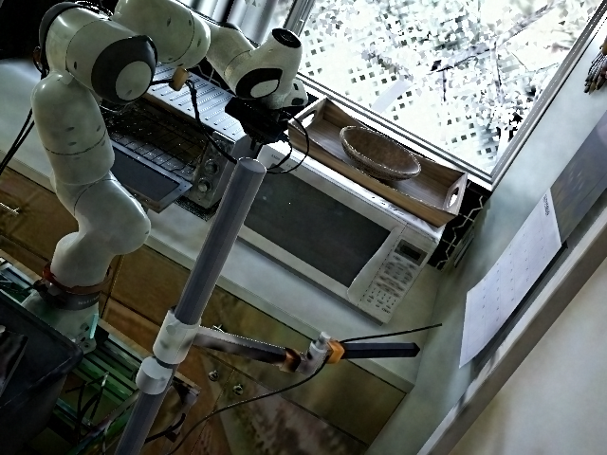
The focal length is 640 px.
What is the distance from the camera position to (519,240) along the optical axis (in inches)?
51.38

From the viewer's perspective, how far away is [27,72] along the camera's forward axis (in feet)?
6.962

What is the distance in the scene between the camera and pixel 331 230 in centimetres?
168.2

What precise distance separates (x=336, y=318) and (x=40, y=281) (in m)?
0.754

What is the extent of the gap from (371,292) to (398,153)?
17.31 inches

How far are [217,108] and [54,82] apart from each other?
33.79 inches

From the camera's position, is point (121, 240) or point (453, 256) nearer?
point (121, 240)

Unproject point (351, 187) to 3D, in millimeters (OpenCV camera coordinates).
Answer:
(125, -105, 1668)

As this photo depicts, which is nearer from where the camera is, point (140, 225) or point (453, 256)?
point (140, 225)

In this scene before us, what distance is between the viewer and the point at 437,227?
5.492 ft

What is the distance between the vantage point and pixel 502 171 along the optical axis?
2029 millimetres

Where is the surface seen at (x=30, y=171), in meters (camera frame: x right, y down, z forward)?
(-0.722, -0.149, 1.696)

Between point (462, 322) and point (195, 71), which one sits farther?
point (195, 71)

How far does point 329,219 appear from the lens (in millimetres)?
1673

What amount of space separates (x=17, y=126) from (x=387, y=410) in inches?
51.06

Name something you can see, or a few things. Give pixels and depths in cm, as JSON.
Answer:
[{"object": "wooden bowl", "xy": [369, 157], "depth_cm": 184.6}]

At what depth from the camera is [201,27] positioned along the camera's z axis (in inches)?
44.89

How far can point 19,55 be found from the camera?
2185 millimetres
